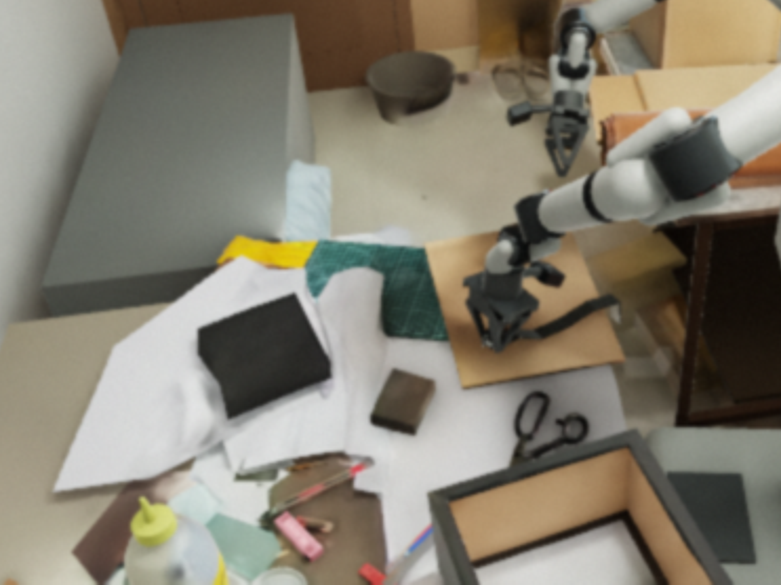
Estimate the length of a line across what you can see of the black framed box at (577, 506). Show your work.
Physical size: about 28.6 cm
Edge pixels: (429, 506), (684, 506)
Apparent size = 684 - 429 = 255 px
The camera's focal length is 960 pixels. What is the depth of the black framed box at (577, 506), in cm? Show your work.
Distance = focal length * physical size / apparent size = 960 * 28.6 / 255 = 107.7 cm
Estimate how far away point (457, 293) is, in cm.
157.4
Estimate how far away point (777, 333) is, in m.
2.266
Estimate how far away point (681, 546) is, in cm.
109.1
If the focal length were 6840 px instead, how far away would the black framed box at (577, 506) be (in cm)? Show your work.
Distance = focal length * physical size / apparent size = 6840 * 28.6 / 255 = 767.2 cm
